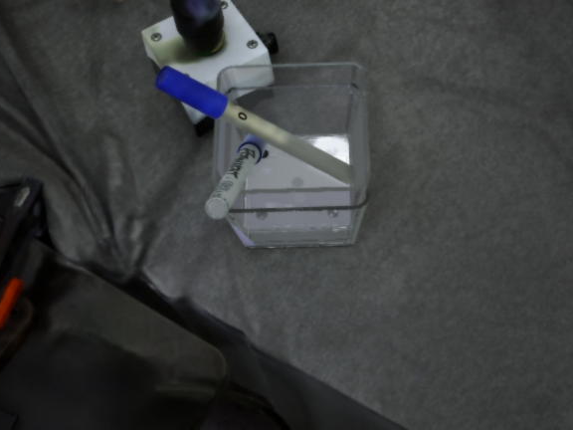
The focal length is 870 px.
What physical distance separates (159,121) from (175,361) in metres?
0.201

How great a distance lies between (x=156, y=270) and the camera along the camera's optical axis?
63.2cm

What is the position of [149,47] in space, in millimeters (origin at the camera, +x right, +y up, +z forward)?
(-104, 128, 664)

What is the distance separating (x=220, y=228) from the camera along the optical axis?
64.3cm

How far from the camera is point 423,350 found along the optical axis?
59.1cm

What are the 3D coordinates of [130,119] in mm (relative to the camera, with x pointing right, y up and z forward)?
(-124, 76, 696)

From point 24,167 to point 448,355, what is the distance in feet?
1.083

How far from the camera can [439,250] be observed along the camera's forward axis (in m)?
0.625

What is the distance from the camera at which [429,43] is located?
28.18 inches

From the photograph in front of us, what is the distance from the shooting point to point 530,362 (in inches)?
22.85

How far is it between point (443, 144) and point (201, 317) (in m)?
0.227

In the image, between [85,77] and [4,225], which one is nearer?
[4,225]

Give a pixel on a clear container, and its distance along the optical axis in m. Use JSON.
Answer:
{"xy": [317, 231], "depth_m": 0.598}

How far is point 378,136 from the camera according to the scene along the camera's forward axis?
67.5cm

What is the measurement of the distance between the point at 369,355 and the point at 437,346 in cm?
4.7

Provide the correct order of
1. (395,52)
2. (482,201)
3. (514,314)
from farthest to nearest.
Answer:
(395,52) → (482,201) → (514,314)

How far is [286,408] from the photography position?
72.6cm

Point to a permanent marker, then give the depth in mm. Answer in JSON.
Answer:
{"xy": [214, 203], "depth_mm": 491}

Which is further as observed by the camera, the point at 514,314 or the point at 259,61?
the point at 259,61
